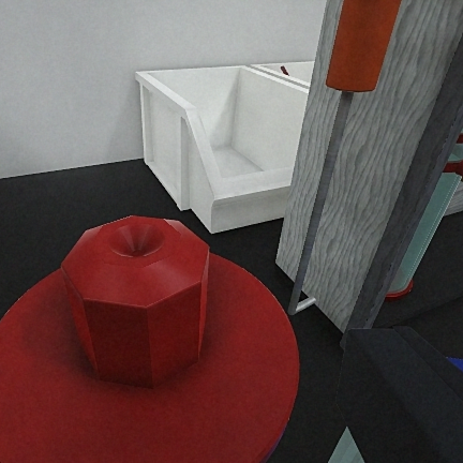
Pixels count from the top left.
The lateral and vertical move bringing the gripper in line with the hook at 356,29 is 2 inches right and 3 inches up.
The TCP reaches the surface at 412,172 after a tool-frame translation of 4 inches right, 1 inch up and 4 inches forward.
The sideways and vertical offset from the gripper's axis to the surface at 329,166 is 2 inches right and 1 inch up.
